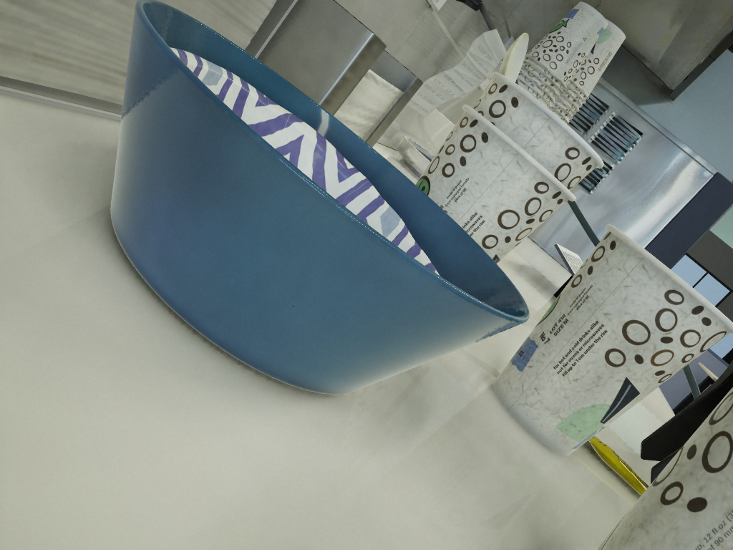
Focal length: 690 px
Input: How much farther away does the yellow packet seen at (620, 470) sit than the blue bowl seen at (320, 281)?
Output: 239 millimeters
Input: Checking: how far is the spot at (570, 423) from my camera right now?
Output: 375 millimeters
Input: Give me the depth of the spot at (422, 228).
Output: 328 millimeters
